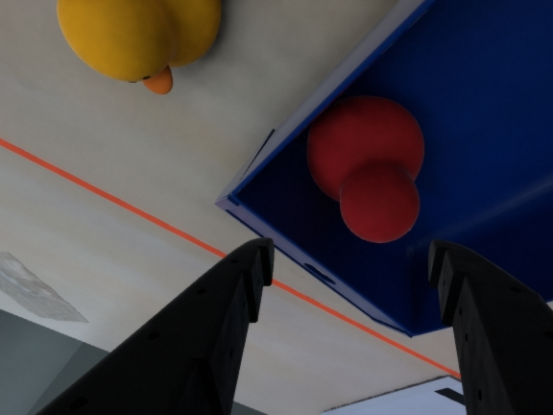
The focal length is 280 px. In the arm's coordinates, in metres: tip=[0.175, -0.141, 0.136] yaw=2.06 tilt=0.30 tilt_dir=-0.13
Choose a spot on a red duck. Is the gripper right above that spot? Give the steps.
Red duck: pixel (369, 134)
Going straight down, the gripper lands at: (338, 171)
Error right in the image ≈ 0.008 m
Error up in the image ≈ 0.014 m
Image right, in the arm's axes = (cos(yaw), sin(yaw)) = (cos(2.06), sin(2.06)) = (-0.470, 0.883)
Image up, in the arm's axes = (-sin(yaw), cos(yaw)) = (-0.883, -0.470)
Move = error right × image right + error up × image up = 0.008 × (-0.470, 0.883) + 0.014 × (-0.883, -0.470) = (-0.016, 0.000) m
Target = tip + move = (0.175, -0.141) + (-0.016, 0.000) = (0.159, -0.141) m
Length of the move = √((-0.016)² + 0.000²) = 0.016 m
Lined up (within 0.02 m)? 0.016 < 0.02, so yes
